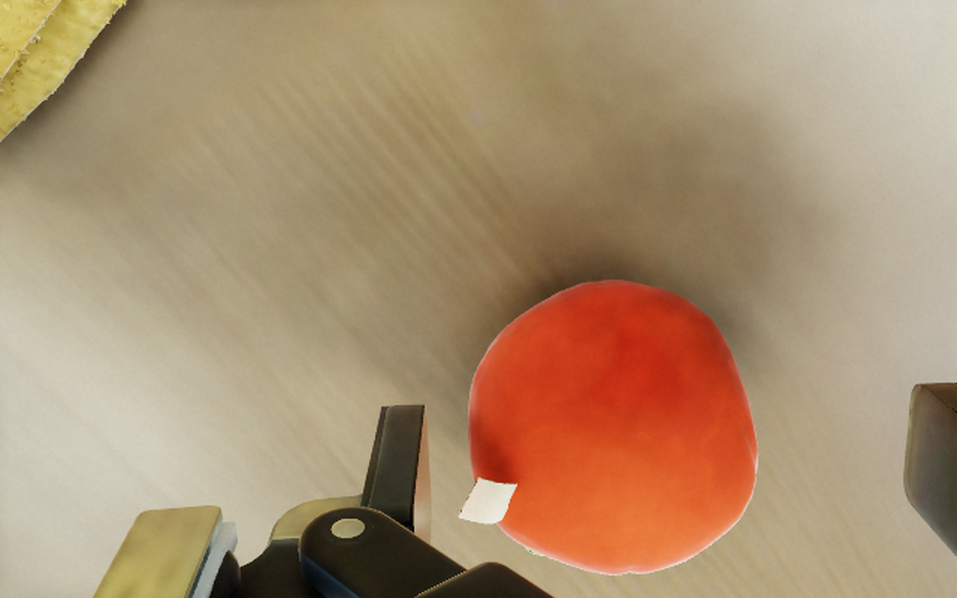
What is the depth value of the surface at (956, 244) (millimetres)? Leave out the unit.

186

How does the arm need to move the fingertips, in the gripper frame, to reach the surface at (413, 254) (millimetres)? Leave out the unit. Use signs: + is right and down and forward.

-44, -25, 20

Distance from the jaw tips to the surface at (265, 392) along the approach axis (millimetres)? Leave out the unit.

25

Left or right: where is the surface at (956, 244) relative to the jaws?

right

right of the claw: the surface at (265, 392)?

No

The surface at (956, 244): does the gripper go up or down in its camera picture to point straight at it?

up

